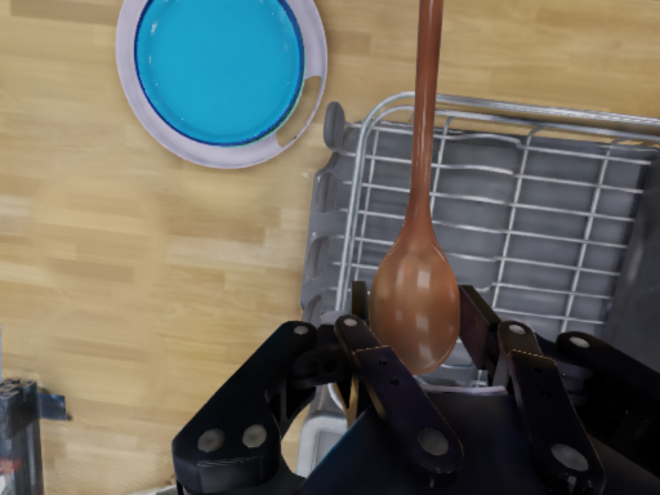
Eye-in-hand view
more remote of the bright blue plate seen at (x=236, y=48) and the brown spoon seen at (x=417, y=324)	The bright blue plate
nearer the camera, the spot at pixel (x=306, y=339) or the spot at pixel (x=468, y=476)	The spot at pixel (x=468, y=476)
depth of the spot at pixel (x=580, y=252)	377 millimeters
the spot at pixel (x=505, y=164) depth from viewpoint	379 millimeters
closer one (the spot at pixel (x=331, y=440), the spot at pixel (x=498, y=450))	The spot at pixel (x=498, y=450)
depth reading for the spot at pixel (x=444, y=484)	64 millimeters
